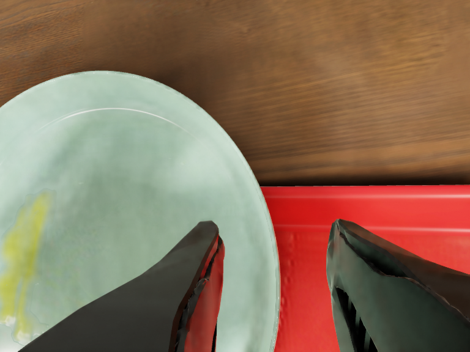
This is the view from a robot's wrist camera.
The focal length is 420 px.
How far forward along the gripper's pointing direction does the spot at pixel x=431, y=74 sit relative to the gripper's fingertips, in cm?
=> 10.8 cm.
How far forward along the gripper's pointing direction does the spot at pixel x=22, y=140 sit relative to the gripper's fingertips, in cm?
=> 11.8 cm.
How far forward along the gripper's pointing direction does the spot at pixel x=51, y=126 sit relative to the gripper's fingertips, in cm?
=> 11.9 cm.
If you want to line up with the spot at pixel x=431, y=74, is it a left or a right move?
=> Right.
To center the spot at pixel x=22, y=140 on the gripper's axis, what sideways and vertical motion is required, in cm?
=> 12.0 cm to the left, then 2.2 cm down.
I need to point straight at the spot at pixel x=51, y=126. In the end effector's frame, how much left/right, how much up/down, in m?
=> 0.104 m to the left, then 0.015 m down.
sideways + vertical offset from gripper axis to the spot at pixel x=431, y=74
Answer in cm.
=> 8.1 cm to the right, then 1.4 cm up.
